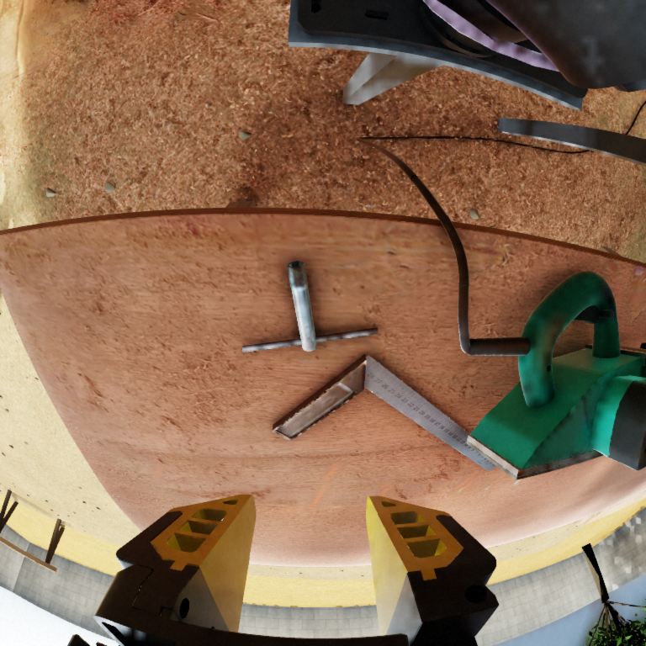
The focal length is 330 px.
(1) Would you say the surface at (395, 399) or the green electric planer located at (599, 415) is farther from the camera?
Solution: The surface at (395, 399).
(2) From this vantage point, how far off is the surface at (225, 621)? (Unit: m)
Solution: 0.076 meters.
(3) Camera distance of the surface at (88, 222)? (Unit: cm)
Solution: 20.5 centimeters.
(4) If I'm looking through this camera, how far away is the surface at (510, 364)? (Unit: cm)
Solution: 29.4 centimeters.
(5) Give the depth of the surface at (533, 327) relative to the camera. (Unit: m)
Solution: 0.214 meters.
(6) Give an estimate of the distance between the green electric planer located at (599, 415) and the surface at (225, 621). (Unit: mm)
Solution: 273 millimeters.
